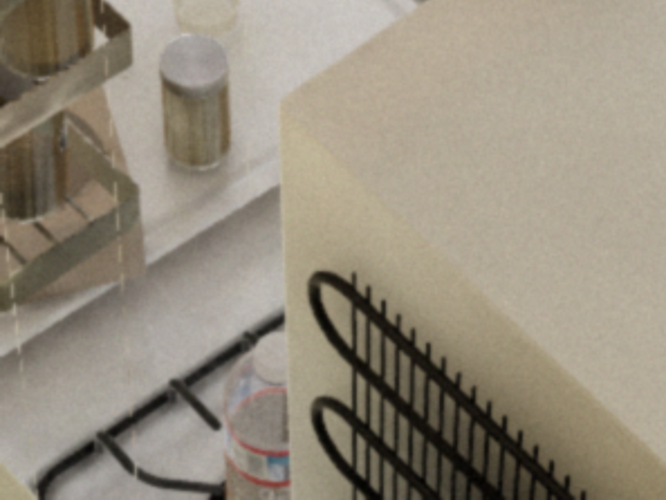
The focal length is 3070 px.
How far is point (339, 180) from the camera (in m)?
1.201
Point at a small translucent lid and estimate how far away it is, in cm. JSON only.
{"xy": [209, 10], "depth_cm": 210.1}
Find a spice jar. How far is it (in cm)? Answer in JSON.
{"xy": [205, 142], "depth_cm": 199.1}
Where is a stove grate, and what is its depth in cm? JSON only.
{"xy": [122, 458], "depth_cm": 189.3}
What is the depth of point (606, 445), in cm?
114.9
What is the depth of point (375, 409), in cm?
130.4
